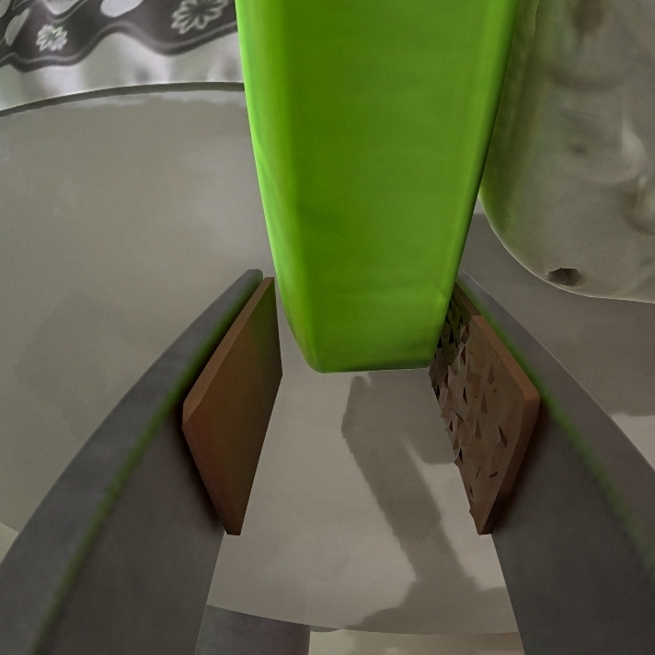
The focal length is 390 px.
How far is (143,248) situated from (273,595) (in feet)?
0.502

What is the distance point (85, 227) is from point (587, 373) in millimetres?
197

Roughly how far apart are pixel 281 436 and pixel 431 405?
54mm

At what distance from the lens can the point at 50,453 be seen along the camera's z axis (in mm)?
140

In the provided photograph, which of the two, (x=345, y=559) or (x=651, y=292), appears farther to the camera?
(x=345, y=559)

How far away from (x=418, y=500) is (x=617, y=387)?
9.2 centimetres

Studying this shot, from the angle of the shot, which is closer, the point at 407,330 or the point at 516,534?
the point at 516,534

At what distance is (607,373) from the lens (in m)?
0.121

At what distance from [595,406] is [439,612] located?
0.543 feet

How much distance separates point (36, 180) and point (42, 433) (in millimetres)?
109

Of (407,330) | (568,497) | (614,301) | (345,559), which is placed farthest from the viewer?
(345,559)

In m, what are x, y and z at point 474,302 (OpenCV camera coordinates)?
(0.025, -0.005, 0.063)

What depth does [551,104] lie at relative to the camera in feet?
0.125

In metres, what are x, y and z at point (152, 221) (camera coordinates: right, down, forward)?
(-0.061, -0.038, 0.123)

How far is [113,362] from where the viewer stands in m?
0.131

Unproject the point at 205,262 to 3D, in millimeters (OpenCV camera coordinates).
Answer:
(-41, -22, 124)

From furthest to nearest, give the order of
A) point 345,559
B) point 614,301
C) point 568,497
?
point 345,559 → point 614,301 → point 568,497

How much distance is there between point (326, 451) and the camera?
0.131 meters

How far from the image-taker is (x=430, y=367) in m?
0.087

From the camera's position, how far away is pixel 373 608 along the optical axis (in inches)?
5.57

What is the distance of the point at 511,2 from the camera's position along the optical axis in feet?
0.075

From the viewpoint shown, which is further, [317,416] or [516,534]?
[317,416]

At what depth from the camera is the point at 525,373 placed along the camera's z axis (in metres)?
0.042
